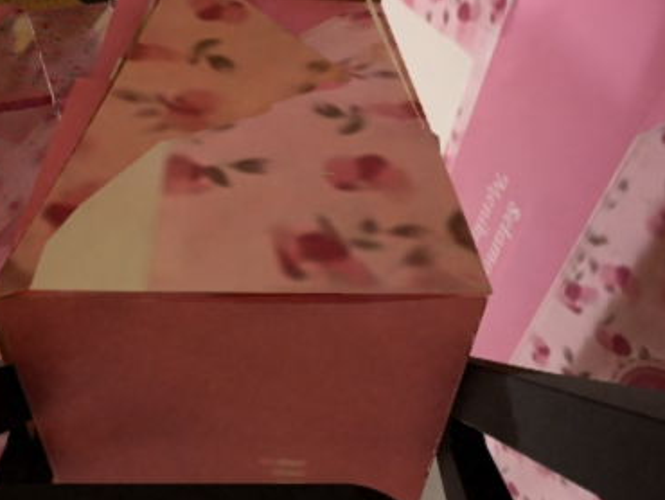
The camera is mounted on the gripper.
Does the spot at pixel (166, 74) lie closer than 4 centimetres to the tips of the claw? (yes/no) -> No
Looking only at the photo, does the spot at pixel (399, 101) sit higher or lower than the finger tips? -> Higher
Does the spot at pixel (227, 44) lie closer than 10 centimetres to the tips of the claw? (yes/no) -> Yes
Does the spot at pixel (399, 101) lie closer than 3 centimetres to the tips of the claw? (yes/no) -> No
